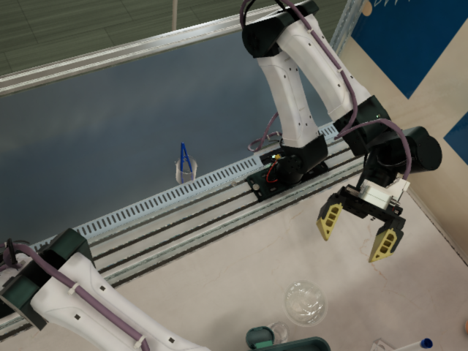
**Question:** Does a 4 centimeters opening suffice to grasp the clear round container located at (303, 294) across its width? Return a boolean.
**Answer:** False

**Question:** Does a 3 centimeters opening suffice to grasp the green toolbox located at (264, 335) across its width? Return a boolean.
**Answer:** False

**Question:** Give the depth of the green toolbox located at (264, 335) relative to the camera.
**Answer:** In camera coordinates, the green toolbox located at (264, 335) has a depth of 74.9 centimeters.

